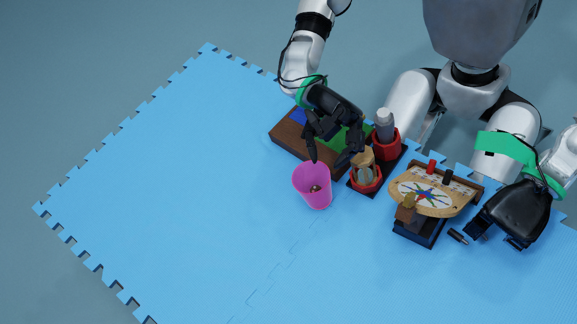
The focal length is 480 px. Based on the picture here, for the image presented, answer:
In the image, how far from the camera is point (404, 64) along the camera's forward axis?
1.586m

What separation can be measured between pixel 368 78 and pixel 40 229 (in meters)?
1.196

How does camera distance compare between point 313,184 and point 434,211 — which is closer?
point 434,211

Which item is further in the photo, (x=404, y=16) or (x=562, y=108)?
(x=404, y=16)

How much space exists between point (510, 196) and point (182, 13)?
5.605 feet

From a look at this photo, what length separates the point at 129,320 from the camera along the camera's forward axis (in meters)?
1.319

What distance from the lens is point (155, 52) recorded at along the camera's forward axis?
196.1 centimetres

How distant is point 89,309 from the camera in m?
1.369

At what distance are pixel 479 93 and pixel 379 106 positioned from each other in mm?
540

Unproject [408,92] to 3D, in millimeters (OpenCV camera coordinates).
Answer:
(271, -157, 1083)

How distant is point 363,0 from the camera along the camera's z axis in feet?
5.954

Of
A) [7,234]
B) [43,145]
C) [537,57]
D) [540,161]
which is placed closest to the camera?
[540,161]

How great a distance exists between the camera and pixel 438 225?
2.754ft

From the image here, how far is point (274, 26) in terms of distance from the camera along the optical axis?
186.3 cm

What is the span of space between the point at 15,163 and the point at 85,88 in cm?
39.7

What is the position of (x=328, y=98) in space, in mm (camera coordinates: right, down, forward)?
(64, -101, 763)

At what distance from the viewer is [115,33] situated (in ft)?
6.924

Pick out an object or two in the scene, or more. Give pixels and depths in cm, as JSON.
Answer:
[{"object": "easel", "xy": [425, 235], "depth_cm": 81.9}, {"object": "pink cup", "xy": [306, 173], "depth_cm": 93.0}]
